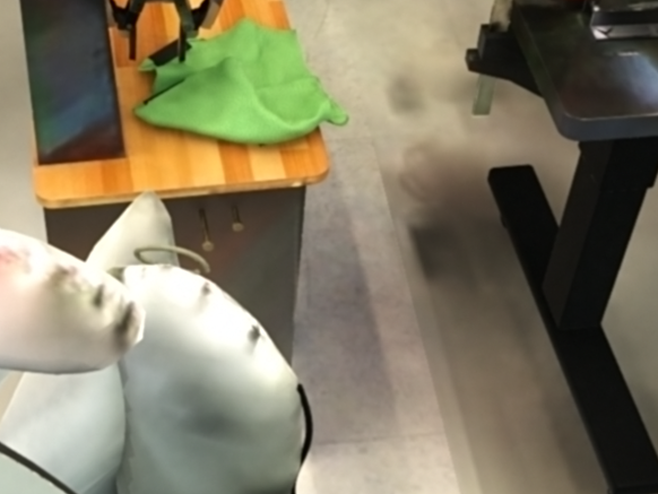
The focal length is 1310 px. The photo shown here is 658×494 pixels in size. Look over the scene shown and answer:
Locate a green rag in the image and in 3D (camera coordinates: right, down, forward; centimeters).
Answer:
[247, 72], at (-8.3, -17.5, 132.9)

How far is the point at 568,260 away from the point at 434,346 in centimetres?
25.5

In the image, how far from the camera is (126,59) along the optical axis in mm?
1408

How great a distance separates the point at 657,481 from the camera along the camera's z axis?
1.649m

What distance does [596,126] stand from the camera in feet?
3.860

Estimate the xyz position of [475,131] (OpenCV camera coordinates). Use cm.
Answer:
(24.1, -19.1, 224.3)

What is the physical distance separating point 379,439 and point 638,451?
33.4 cm

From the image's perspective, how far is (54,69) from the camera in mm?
1204

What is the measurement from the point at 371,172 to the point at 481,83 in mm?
810

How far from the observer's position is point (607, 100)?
46.84 inches

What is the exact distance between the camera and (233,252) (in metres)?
1.425

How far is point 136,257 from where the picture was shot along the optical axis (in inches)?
25.07

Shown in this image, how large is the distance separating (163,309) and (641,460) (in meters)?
1.175

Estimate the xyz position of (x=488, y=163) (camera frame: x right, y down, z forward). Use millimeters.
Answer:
(258, -135, 2189)

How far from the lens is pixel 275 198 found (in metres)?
1.378
